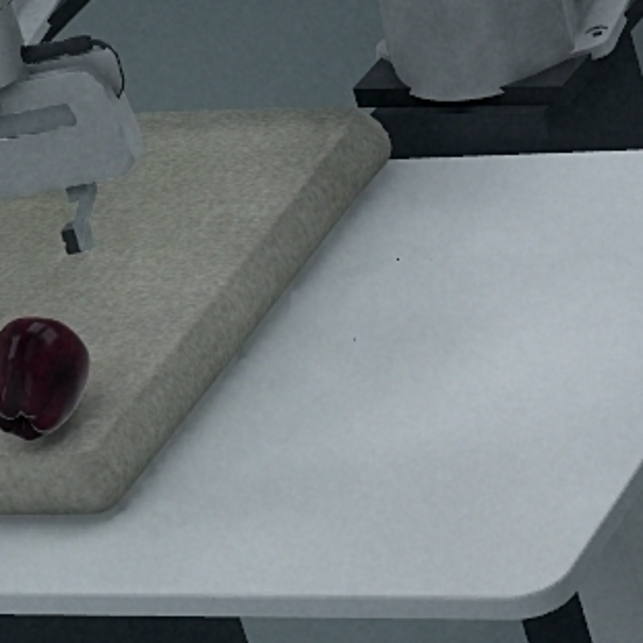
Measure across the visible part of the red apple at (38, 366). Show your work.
Physical size ≈ 7.8 cm
Edge pixels: (15, 435), (54, 320)
Size in the image = √((54 − 15)² + (435 − 320)²) = 121 px
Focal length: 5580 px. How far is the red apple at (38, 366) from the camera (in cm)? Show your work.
Distance from the camera = focal length × physical size ÷ size in the image = 5580 × 7.8 ÷ 121 = 359.7 cm
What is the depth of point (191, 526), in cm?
351.9
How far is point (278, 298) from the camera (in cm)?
374.0
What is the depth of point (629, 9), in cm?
395.5
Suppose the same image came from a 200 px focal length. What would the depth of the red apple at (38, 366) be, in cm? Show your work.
Distance from the camera = focal length × physical size ÷ size in the image = 200 × 7.8 ÷ 121 = 12.9 cm
